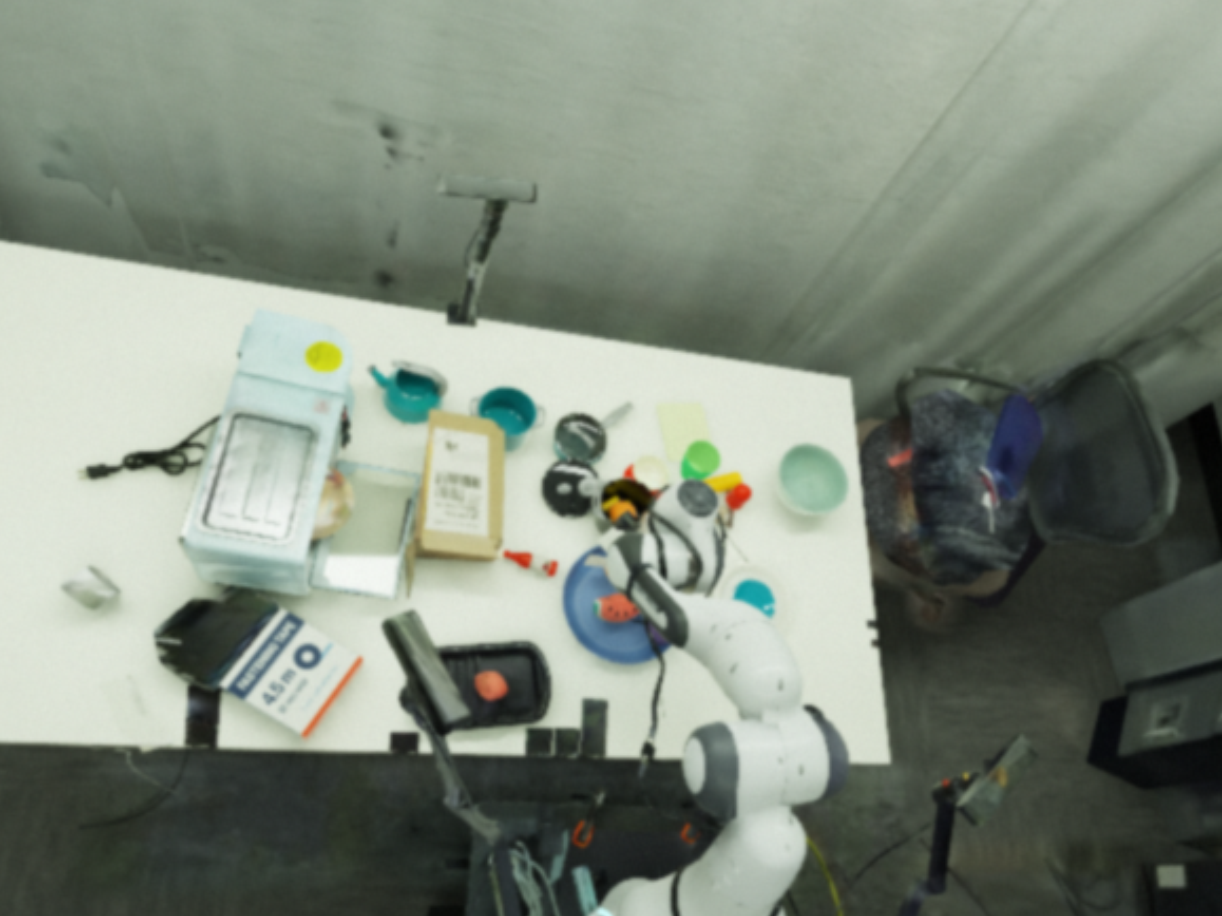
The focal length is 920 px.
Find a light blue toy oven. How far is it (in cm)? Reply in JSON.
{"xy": [277, 355], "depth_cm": 157.4}
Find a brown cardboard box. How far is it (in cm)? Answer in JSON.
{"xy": [452, 442], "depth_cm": 171.4}
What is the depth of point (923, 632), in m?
2.950
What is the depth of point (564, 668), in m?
1.749
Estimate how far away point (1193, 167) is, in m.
1.979
